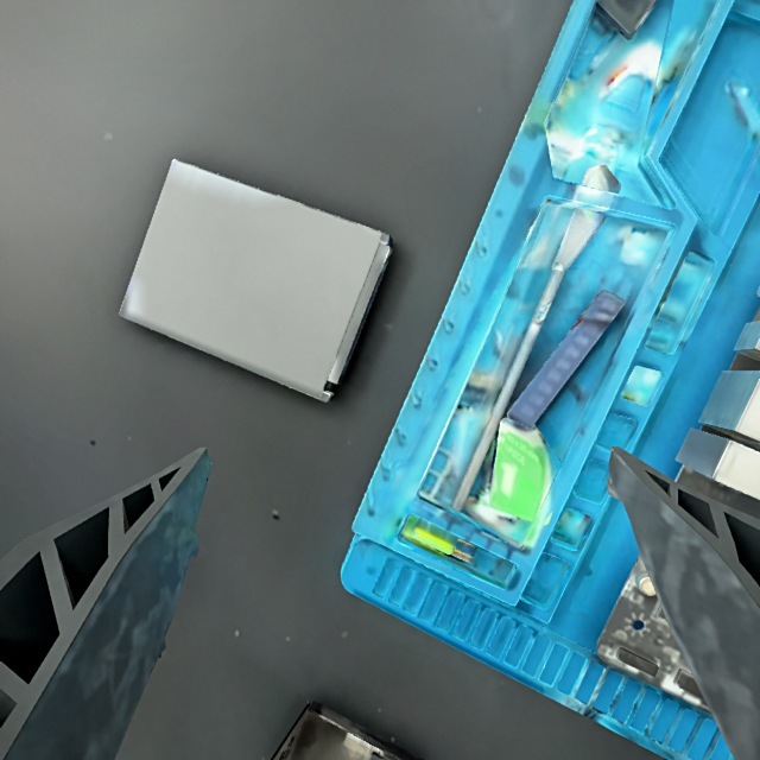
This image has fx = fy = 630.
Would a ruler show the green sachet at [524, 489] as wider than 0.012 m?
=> Yes.
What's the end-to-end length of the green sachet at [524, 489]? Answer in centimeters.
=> 3.5 cm.
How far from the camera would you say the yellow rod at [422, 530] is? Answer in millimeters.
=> 240 mm.
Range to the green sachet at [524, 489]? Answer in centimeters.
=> 23.4 cm.
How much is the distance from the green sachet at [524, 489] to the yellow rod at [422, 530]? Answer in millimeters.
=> 41 mm.
